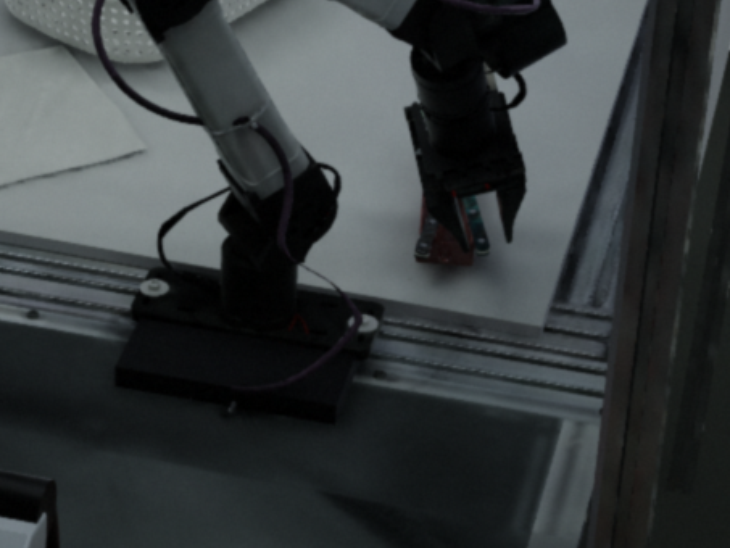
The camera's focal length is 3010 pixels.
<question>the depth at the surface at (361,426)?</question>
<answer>about 2.38 metres</answer>
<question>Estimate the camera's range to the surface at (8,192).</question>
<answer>about 2.64 metres</answer>
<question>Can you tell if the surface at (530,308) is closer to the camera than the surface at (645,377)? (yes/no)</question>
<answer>no</answer>
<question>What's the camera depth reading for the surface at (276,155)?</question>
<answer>about 2.33 metres</answer>
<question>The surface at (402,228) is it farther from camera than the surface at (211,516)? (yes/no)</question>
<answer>yes</answer>
